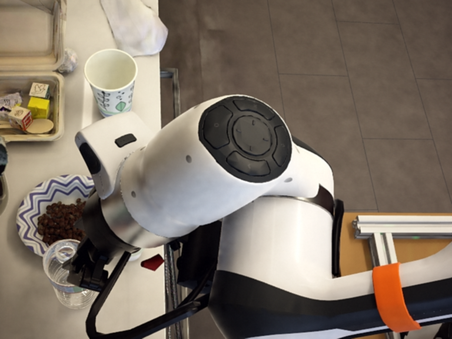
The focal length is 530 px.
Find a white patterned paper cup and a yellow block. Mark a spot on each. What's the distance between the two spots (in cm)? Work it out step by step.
White patterned paper cup: at (120, 76), depth ≈ 96.3 cm
Yellow block: at (37, 107), depth ≈ 91.4 cm
Difference in the image plane ≈ 14.6 cm
Depth difference = 96.3 - 91.4 = 4.9 cm
Straight-line distance = √(difference in the image plane² + depth difference²) = √(14.6² + 4.9²) = 15.4 cm
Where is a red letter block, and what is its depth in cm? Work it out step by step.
Pixel: (22, 115)
Opposite edges: (8, 114), (32, 122)
Size in pixels = √((32 - 8)² + (122 - 114)²) = 25 px
Actual size ≈ 4.2 cm
Depth = focal length · actual size / size in pixels = 530 · 4.2 / 25 = 89.0 cm
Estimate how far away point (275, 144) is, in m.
0.380
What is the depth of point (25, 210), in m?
0.842
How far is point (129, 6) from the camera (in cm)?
110.5
